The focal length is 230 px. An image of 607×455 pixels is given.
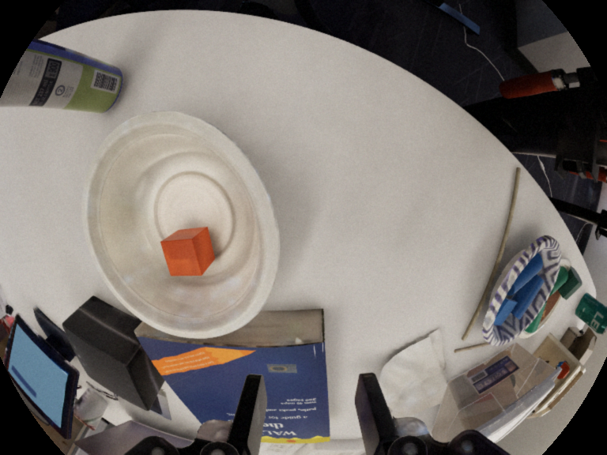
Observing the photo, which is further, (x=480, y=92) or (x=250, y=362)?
(x=480, y=92)

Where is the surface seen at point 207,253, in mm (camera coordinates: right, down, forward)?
(-75, 21, 166)

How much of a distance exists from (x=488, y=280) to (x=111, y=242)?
374 millimetres

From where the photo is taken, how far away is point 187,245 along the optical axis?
0.14 metres

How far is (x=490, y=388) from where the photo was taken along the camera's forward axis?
19.2 cm

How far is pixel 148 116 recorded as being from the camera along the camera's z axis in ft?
0.31

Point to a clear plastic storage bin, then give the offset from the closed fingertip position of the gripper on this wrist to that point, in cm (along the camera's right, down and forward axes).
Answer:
[490,389], offset (27.2, 16.7, 10.6)

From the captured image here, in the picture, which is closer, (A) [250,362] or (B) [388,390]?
(A) [250,362]

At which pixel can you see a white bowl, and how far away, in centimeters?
(139,200), 15.7 centimeters

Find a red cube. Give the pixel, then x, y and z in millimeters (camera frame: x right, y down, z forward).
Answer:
(190, 246), at (-79, 14, 145)

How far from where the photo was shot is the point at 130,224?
0.16 m

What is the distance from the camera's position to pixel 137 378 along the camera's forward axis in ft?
0.54

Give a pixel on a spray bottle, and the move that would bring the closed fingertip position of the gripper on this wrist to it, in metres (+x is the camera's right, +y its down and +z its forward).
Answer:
[94,84], offset (-0.173, -0.188, 0.016)

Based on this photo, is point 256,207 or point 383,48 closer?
point 256,207

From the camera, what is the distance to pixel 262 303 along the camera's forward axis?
128 millimetres

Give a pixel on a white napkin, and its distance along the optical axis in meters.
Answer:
(406, 378), 0.221 meters

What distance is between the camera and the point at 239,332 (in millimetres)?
173

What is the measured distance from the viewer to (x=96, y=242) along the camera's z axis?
0.401 ft

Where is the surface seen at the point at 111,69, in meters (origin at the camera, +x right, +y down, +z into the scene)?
(-0.170, -0.139, 0.113)

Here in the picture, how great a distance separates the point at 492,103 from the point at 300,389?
497mm

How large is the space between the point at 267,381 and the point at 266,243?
0.491 feet

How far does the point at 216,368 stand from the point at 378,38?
1169 millimetres
